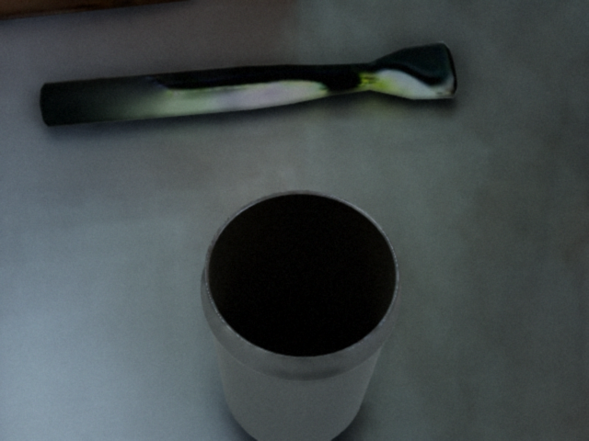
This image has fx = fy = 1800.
Input: Find the depth of the spot at pixel <392, 277>. Tell me briefly.
Output: Maybe 51.1 cm.
Input: Checking: how far is the spot at pixel <392, 277> from the metal cup at <279, 310>? Tell me briefly.
Output: Around 6.4 cm, point to point.
Input: What distance separates the spot at pixel <160, 214> from the camera? Tell me briefly.
Output: Approximately 60.4 cm.
